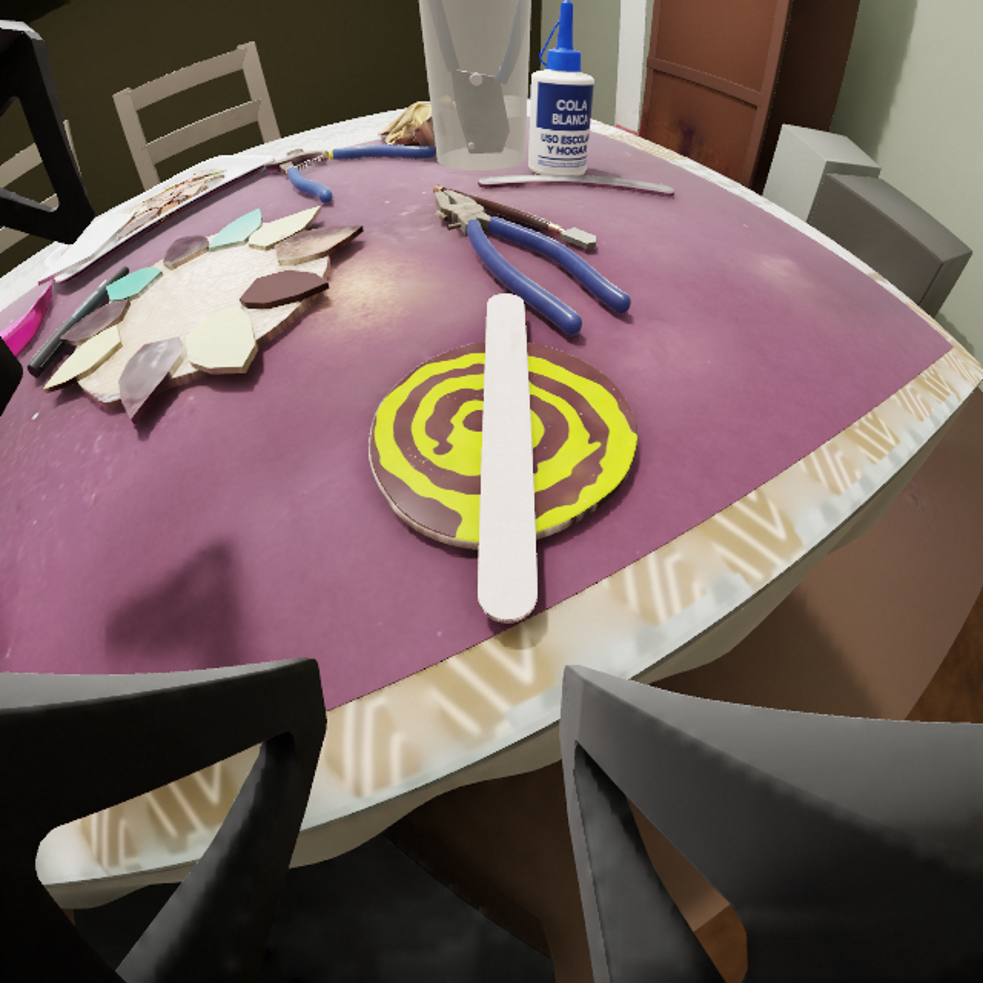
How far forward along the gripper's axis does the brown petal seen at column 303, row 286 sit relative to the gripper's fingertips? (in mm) 204
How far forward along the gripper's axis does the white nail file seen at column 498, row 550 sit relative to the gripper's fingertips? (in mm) 89
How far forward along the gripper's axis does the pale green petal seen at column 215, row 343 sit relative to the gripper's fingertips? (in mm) 172
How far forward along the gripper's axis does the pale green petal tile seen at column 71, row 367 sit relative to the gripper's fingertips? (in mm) 176
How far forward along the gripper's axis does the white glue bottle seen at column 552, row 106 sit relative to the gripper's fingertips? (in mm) 296
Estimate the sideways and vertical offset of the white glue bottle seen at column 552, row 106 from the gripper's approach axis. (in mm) right: 61, then up: 331
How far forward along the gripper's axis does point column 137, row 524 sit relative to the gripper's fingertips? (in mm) 111
